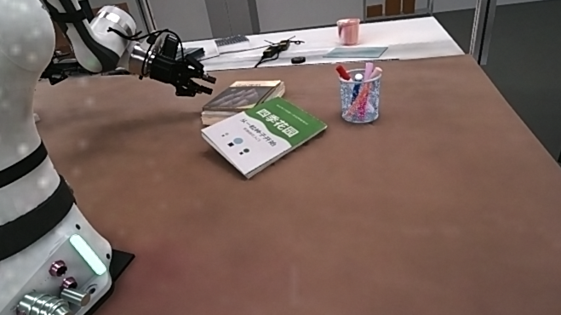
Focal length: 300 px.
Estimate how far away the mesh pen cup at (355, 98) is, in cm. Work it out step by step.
True size ~ 8.9 cm
Endpoints: (341, 99), (378, 98)
Apparent size = sqrt((378 - 341)**2 + (99 - 98)**2) = 37 px
Distance from the camera = focal length * true size / apparent size = 300 * 8.9 / 37 = 72.2 cm
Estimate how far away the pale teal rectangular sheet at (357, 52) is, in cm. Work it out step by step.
True size ~ 22.2 cm
Endpoints: (328, 52), (383, 52)
Apparent size = 383 - 328 = 55 px
Distance from the camera = focal length * true size / apparent size = 300 * 22.2 / 55 = 121.1 cm
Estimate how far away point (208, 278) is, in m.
0.397
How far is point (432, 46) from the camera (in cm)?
113.1
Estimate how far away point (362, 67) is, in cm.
104.6
